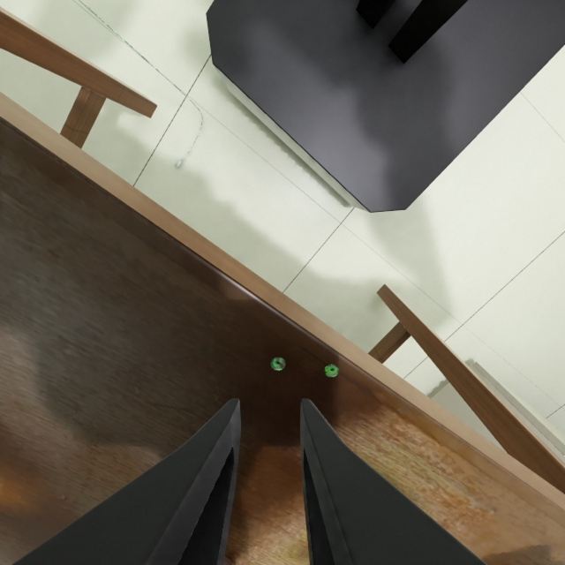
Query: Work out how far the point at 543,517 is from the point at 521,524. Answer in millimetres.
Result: 11 millimetres
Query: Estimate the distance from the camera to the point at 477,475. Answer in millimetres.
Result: 141 millimetres
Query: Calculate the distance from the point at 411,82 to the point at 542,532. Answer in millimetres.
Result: 760 millimetres
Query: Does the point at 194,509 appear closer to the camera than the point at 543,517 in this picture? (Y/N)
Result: Y
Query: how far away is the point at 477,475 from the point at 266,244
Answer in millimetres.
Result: 906 millimetres
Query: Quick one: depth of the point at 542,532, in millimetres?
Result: 153 millimetres
